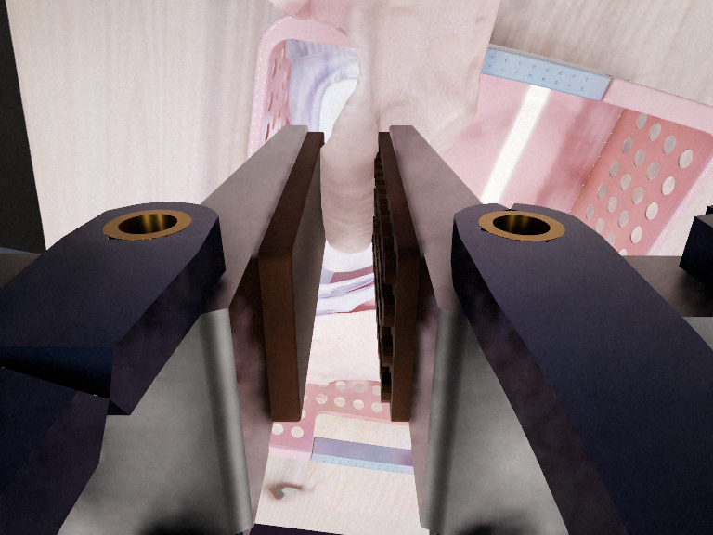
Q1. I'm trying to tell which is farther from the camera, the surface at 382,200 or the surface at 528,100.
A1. the surface at 528,100

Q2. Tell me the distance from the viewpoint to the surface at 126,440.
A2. 0.041 meters

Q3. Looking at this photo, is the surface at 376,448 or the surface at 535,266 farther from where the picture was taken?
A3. the surface at 376,448

